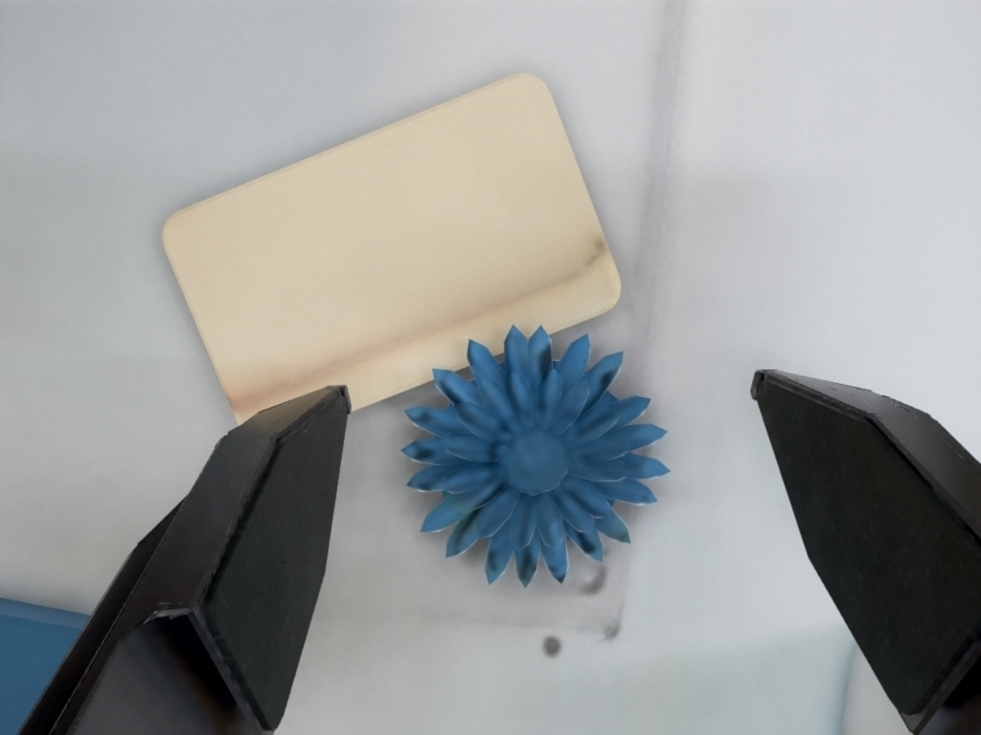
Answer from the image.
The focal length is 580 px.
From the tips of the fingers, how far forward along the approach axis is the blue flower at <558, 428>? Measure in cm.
1.0cm
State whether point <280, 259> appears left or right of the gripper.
left
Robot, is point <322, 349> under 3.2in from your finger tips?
yes
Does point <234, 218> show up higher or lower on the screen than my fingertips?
higher
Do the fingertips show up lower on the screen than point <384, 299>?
yes
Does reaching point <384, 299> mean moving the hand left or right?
left
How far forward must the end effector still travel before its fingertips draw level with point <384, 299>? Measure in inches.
1.1in
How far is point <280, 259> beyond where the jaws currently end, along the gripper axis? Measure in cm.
3.3cm
